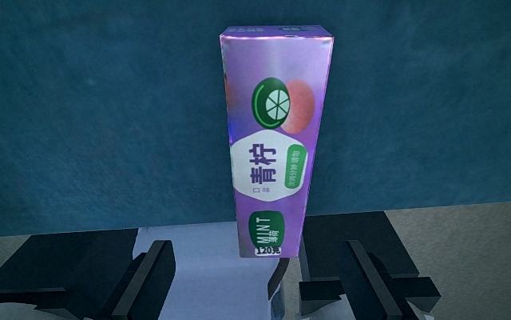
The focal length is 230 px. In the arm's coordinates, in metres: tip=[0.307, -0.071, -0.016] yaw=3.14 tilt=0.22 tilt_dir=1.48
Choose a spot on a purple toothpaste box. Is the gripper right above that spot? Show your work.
Purple toothpaste box: at (267, 75)
Where the gripper would land: (257, 180)
Gap right in the picture ≈ 0.005 m
Gap up in the picture ≈ 0.071 m
Picture right, in the arm's axes = (cos(yaw), sin(yaw)) = (cos(3.14), sin(3.14)) = (-1.000, 0.002)
Picture up, in the arm's axes = (-sin(yaw), cos(yaw)) = (-0.002, -1.000)
Move = gap right × picture right + gap up × picture up = 0.005 × (-1.000, 0.002) + 0.071 × (-0.002, -1.000) = (-0.005, -0.071) m
Goal = tip + move = (0.307, -0.071) + (-0.005, -0.071) = (0.302, -0.142) m
Distance to move = √((-0.005)² + (-0.071)²) = 0.071 m
Lined up (within 0.02 m)? 0.071 ≥ 0.02, so no
